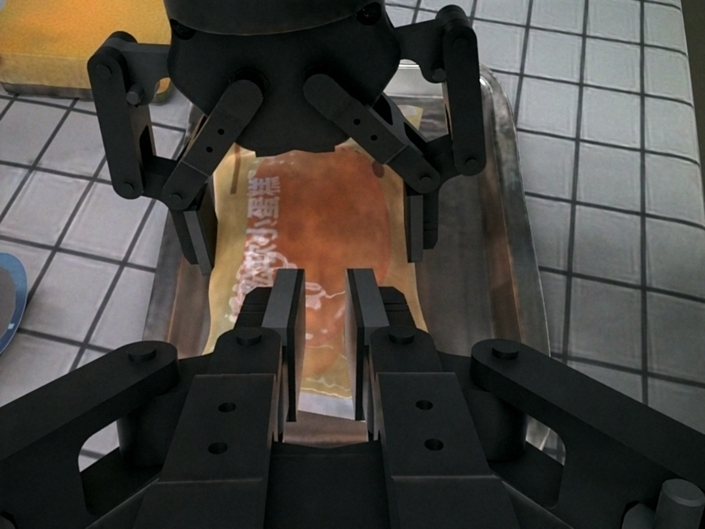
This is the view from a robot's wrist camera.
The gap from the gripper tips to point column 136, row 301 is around 190 millimetres.
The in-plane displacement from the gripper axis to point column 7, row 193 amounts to 178 millimetres to the left and 17 millimetres down.
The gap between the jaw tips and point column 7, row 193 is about 273 millimetres.
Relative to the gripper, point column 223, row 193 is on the left.
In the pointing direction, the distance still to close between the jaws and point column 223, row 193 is 144 millimetres.
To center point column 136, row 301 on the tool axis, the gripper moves 96 millimetres to the left and 61 millimetres down.
